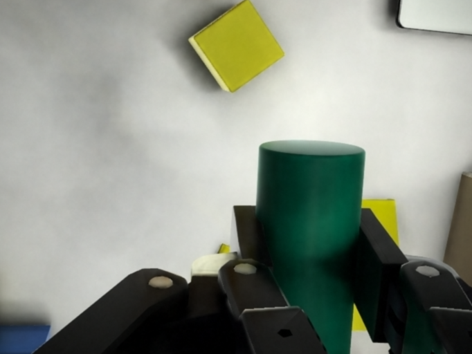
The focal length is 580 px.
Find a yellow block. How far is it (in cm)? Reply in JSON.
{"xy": [224, 46], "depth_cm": 25.1}
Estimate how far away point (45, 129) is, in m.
0.28
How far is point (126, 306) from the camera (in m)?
0.11
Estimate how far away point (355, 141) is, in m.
0.30
